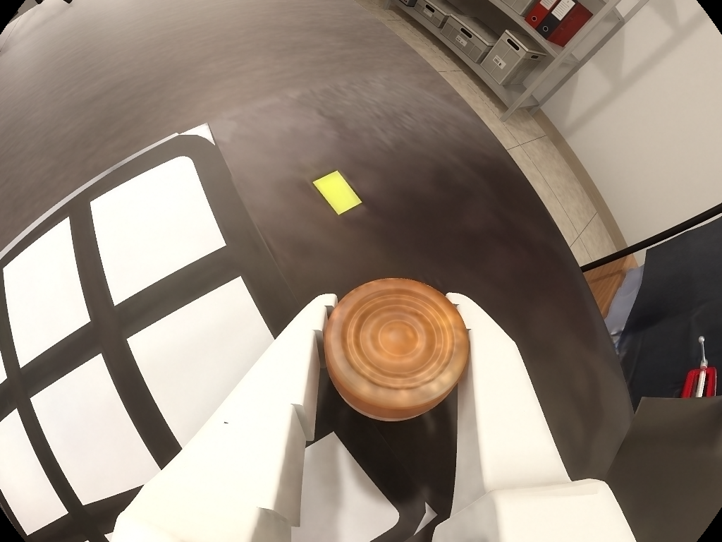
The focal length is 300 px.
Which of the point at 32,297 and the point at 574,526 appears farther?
the point at 32,297

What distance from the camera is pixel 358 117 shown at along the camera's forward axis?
0.448 feet

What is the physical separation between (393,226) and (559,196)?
1699 millimetres

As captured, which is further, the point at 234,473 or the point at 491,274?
the point at 491,274

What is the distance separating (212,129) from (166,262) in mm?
65

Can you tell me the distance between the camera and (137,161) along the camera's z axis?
3.91 inches

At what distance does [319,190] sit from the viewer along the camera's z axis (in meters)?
0.118

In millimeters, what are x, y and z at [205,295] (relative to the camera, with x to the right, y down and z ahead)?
(-55, 9, 95)

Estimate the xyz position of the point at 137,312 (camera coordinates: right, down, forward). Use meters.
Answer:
(-0.081, 0.015, 0.085)

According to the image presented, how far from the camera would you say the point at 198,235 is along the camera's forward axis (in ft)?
0.327

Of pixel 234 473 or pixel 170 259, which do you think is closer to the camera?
pixel 234 473

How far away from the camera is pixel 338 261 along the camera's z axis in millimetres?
112

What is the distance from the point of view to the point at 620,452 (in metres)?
0.124

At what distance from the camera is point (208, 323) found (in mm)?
92

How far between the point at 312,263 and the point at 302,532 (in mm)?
103

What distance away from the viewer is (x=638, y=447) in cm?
11.4

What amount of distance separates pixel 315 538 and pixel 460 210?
15.5 cm
